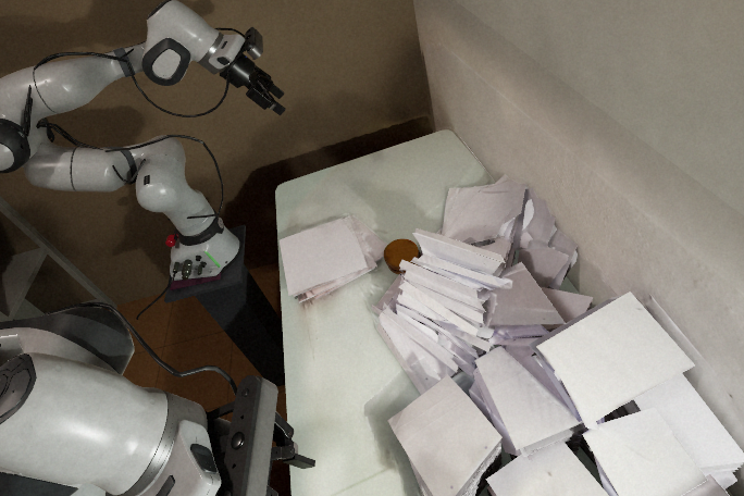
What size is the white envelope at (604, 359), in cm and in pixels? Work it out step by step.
Physical size ~ 18.7 cm
Edge pixels: (558, 390), (658, 324)
Apparent size = sqrt((658 - 558)**2 + (390 - 324)**2) = 120 px
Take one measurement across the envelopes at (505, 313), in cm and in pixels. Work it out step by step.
Physical size ~ 13.1 cm
Edge pixels: (485, 326), (542, 292)
Apparent size = sqrt((542 - 485)**2 + (326 - 292)**2) = 66 px
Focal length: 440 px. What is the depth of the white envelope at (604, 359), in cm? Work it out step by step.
Distance = focal length * physical size / apparent size = 440 * 18.7 / 120 = 68.6 cm
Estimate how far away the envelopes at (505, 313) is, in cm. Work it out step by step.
Distance = focal length * physical size / apparent size = 440 * 13.1 / 66 = 87.3 cm
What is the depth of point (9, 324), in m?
0.479
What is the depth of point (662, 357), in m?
0.660
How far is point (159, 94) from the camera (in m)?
1.625
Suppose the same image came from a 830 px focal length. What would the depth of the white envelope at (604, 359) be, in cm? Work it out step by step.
Distance = focal length * physical size / apparent size = 830 * 18.7 / 120 = 129.3 cm
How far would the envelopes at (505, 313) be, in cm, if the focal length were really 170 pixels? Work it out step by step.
Distance = focal length * physical size / apparent size = 170 * 13.1 / 66 = 33.7 cm
